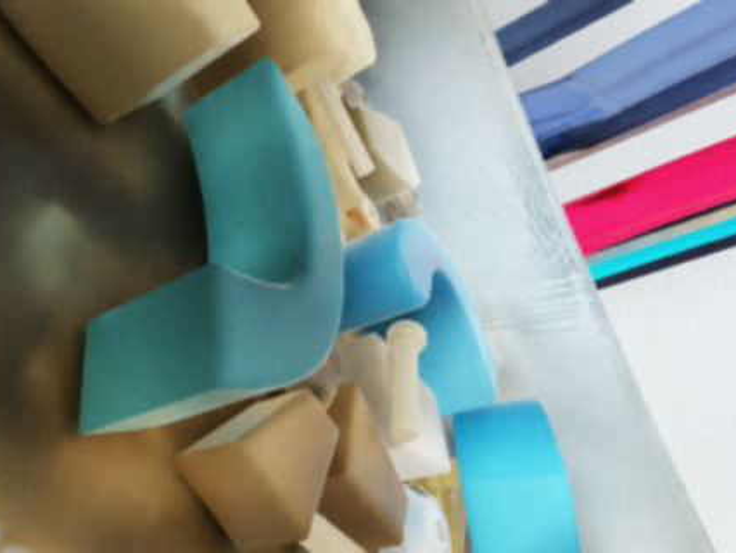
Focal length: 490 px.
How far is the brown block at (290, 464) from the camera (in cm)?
4.6
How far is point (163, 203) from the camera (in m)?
0.054
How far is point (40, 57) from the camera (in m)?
0.046
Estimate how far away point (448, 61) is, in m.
0.124
